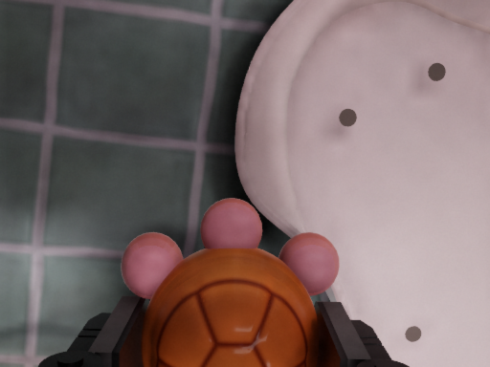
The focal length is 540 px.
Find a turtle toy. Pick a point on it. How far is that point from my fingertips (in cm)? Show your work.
Where the fingertips would meet: at (230, 339), depth ≈ 14.7 cm
Turtle toy: at (197, 292), depth ≈ 13.0 cm
Ahead = object depth - fingertip depth = 13.0 - 14.7 = -1.7 cm
Right of the fingertips ≈ -0.7 cm
Down from the fingertips ≈ -1.6 cm
Straight-line distance = √(ahead² + right² + down²) = √((-1.7)² + (-0.7)² + (-1.6)²) = 2.4 cm
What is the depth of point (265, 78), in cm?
15.9
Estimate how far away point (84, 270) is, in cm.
17.7
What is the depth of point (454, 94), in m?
0.173
